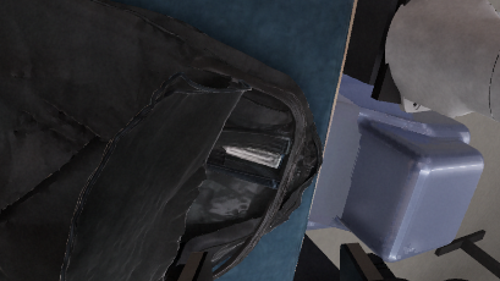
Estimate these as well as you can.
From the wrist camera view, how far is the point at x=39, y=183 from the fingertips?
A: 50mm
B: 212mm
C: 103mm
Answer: B: 212mm
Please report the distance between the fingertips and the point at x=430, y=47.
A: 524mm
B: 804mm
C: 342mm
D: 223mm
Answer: C: 342mm
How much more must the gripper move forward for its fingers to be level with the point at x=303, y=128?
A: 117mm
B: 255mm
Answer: B: 255mm
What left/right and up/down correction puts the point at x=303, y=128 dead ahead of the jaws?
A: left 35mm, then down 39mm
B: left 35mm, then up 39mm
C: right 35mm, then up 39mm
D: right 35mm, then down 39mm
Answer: C: right 35mm, then up 39mm
